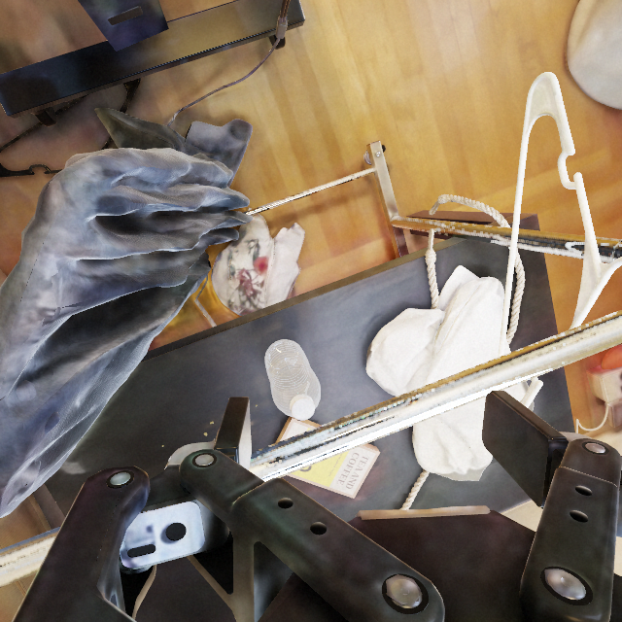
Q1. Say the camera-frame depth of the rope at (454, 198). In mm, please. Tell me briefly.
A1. 775mm, roughly.

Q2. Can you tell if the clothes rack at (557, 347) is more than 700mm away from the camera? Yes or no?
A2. no

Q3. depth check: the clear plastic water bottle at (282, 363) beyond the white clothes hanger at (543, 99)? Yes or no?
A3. yes

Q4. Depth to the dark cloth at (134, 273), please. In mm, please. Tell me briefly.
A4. 414mm or so.

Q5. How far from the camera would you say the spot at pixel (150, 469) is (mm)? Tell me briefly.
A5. 702mm from the camera.

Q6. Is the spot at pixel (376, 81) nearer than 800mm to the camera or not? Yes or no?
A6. no

